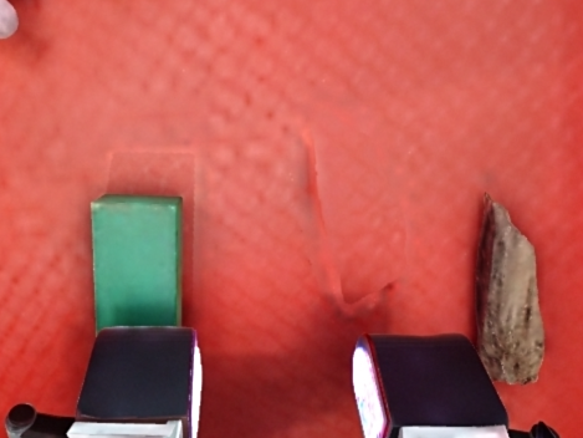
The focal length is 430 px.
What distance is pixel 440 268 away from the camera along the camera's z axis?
17.3cm

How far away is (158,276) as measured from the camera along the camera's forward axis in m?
0.145

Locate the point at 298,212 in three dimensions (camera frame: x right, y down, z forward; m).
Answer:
(0.002, -0.003, 0.160)

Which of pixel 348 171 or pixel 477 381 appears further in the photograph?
pixel 348 171

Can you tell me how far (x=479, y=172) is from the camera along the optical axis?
0.536ft

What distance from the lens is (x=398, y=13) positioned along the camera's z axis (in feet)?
0.474

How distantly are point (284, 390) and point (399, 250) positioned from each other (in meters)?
0.073

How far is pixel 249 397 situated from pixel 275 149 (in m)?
0.101

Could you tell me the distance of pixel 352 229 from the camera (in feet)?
0.538

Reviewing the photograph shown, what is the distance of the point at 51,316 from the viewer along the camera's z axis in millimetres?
160

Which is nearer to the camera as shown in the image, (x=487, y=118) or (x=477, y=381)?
(x=477, y=381)

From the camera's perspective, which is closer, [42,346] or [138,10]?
[138,10]

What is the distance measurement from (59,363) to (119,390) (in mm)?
82

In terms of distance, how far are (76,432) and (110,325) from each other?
0.193ft

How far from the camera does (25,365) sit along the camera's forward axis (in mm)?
164

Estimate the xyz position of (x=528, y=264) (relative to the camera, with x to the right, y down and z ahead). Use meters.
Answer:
(0.082, 0.015, 0.163)

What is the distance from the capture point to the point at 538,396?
0.194 metres
